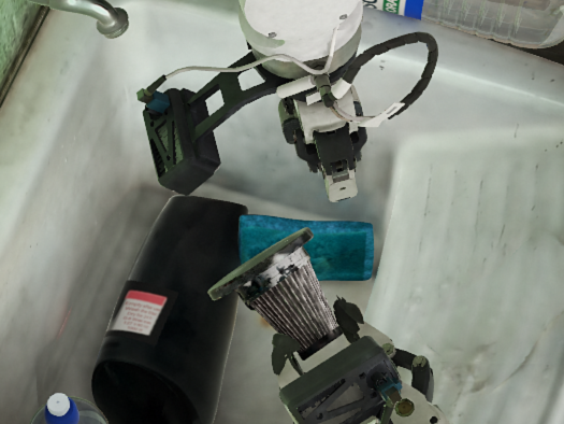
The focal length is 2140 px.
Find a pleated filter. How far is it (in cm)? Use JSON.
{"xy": [306, 318], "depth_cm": 141.7}
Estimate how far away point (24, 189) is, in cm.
158.4
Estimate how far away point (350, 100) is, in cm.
144.5
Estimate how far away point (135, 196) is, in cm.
185.9
